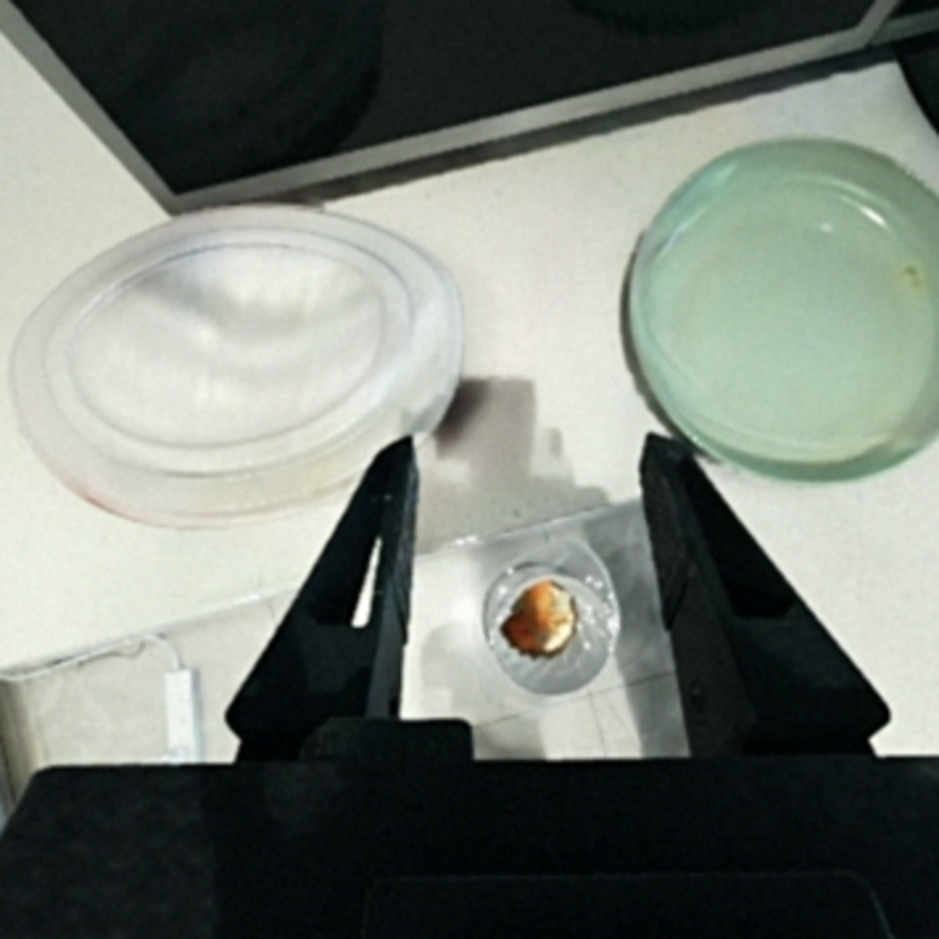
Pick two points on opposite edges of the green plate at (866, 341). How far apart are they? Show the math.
Physical size ≈ 20.3 cm
Edge pixels: (811, 134), (811, 487)
Apparent size = 487 - 134 = 353 px
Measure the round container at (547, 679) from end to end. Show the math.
Physical size ≈ 24.1 cm
Edge pixels: (520, 556), (568, 701)
Apparent size = √((568 - 520)² + (701 - 556)²) = 153 px
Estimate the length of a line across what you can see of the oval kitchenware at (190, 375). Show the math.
Physical size ≈ 23.6 cm
Edge pixels: (13, 411), (463, 321)
Apparent size = √((463 - 13)² + (411 - 321)²) = 459 px
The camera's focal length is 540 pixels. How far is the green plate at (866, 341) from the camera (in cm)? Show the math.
Distance from the camera = focal length · physical size / apparent size = 540 · 20.3 / 353 = 31.1 cm
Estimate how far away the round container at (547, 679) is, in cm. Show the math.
Distance from the camera = focal length · physical size / apparent size = 540 · 24.1 / 153 = 85.1 cm
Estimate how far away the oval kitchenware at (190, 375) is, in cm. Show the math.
Distance from the camera = focal length · physical size / apparent size = 540 · 23.6 / 459 = 27.8 cm
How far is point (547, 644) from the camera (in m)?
1.110
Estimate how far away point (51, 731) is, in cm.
113.3
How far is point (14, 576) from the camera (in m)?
0.322
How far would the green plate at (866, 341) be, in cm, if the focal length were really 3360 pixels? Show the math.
Distance from the camera = focal length · physical size / apparent size = 3360 · 20.3 / 353 = 193.2 cm
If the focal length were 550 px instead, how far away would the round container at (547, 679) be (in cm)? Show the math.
Distance from the camera = focal length · physical size / apparent size = 550 · 24.1 / 153 = 86.6 cm
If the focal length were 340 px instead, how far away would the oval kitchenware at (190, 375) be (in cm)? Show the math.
Distance from the camera = focal length · physical size / apparent size = 340 · 23.6 / 459 = 17.5 cm
